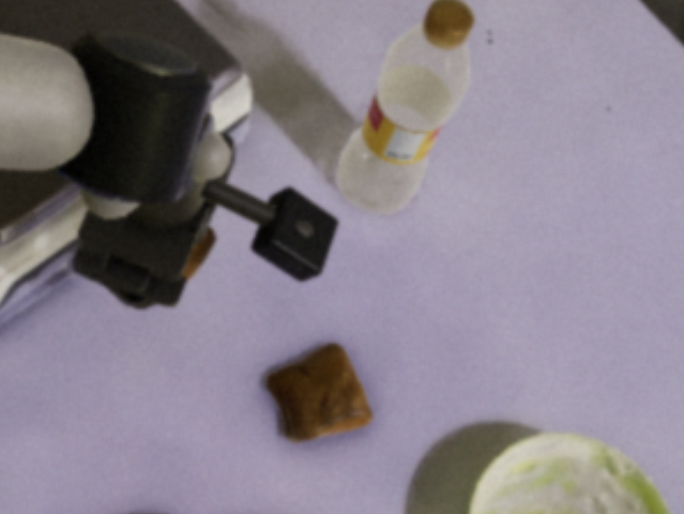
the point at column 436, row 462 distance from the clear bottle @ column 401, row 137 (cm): 25.2
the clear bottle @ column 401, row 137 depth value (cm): 80.9
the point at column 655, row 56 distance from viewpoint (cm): 105.8
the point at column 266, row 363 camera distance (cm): 83.4
